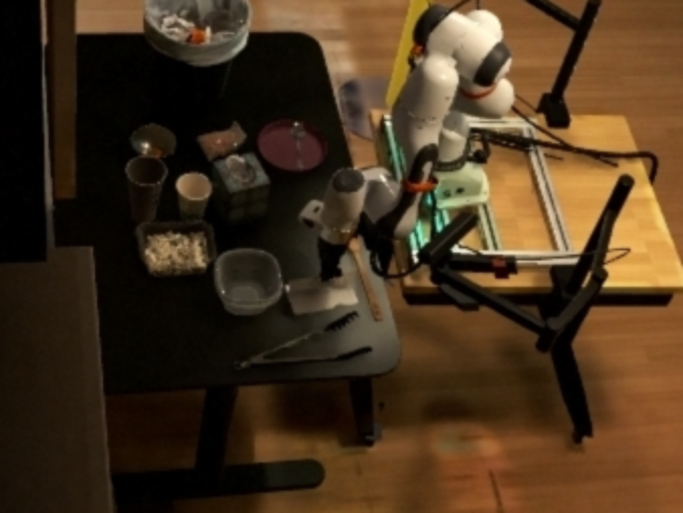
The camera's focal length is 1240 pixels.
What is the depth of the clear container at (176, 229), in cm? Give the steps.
True size ≈ 18.9 cm
Edge pixels: (139, 250), (216, 244)
Apparent size = √((216 − 139)² + (250 − 244)²) = 77 px
Depth = focal length × true size ÷ apparent size = 1240 × 18.9 ÷ 77 = 304.4 cm
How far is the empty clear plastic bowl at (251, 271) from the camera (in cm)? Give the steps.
True size ≈ 16.6 cm
Edge pixels: (214, 281), (282, 281)
Apparent size = 282 − 214 = 68 px
Depth = focal length × true size ÷ apparent size = 1240 × 16.6 ÷ 68 = 302.7 cm
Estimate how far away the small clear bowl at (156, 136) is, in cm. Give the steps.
True size ≈ 11.5 cm
Edge pixels: (131, 143), (175, 143)
Apparent size = 175 − 131 = 44 px
Depth = focal length × true size ÷ apparent size = 1240 × 11.5 ÷ 44 = 324.1 cm
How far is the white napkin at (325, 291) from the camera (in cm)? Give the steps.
True size ≈ 16.1 cm
Edge pixels: (289, 298), (351, 287)
Apparent size = √((351 − 289)² + (298 − 287)²) = 63 px
Depth = focal length × true size ÷ apparent size = 1240 × 16.1 ÷ 63 = 316.9 cm
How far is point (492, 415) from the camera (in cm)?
374.3
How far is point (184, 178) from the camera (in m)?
3.086
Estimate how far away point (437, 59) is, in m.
2.582
